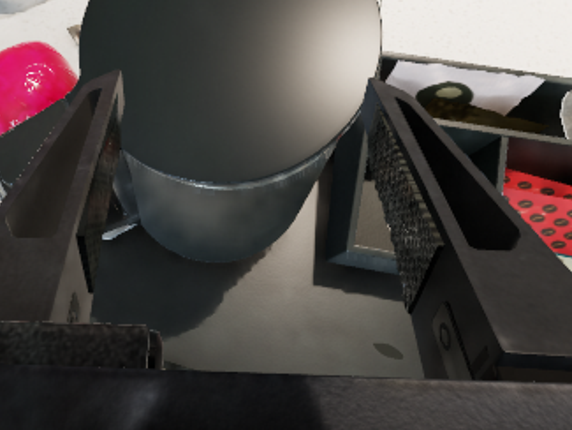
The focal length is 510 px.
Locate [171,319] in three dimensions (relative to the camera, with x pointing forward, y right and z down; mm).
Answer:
(350, -79, 69)

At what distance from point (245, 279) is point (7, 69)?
8.35 inches

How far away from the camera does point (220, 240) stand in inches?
11.25

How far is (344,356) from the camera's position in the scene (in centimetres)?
36.4

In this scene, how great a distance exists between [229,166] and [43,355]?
0.130 meters

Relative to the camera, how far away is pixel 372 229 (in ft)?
1.243

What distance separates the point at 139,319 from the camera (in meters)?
0.346

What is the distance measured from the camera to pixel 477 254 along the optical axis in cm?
8.3

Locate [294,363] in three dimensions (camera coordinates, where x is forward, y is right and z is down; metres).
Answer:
(0.358, 0.002, 0.094)

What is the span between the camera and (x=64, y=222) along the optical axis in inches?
2.92

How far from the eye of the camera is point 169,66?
0.181 metres

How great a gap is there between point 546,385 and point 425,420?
0.013 m

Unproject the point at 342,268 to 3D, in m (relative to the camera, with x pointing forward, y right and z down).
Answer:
(0.375, 0.035, 0.034)

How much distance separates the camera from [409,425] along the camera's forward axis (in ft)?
0.177

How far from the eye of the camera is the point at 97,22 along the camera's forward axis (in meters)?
0.184
